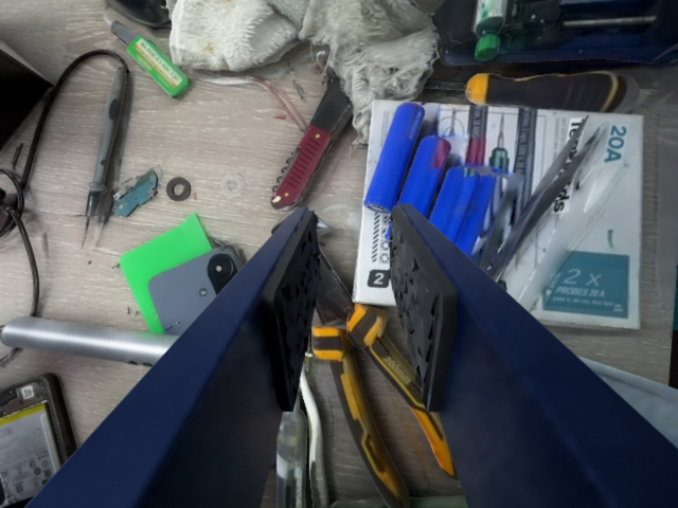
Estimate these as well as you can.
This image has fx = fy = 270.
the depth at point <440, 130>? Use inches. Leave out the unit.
6.9

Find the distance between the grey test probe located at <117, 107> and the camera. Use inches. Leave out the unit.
8.3

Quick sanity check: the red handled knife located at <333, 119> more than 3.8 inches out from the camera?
Yes

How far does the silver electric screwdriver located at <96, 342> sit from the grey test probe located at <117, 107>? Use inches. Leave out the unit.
6.9

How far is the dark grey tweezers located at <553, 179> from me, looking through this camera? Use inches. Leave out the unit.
6.5

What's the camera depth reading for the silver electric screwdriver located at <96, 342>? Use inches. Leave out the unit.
7.2

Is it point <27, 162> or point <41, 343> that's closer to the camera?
point <41, 343>

